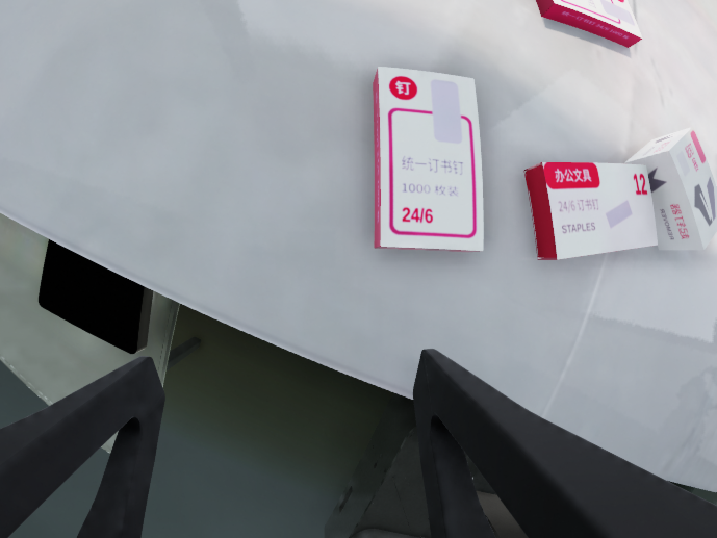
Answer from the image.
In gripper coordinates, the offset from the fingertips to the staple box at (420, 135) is 44 mm right, 46 mm up and 68 mm forward.
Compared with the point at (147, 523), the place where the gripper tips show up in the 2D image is higher.
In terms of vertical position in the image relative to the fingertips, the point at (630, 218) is further up.
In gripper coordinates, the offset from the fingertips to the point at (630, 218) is 145 mm right, 27 mm up and 57 mm forward.
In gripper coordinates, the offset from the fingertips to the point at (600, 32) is 161 mm right, 119 mm up and 114 mm forward.
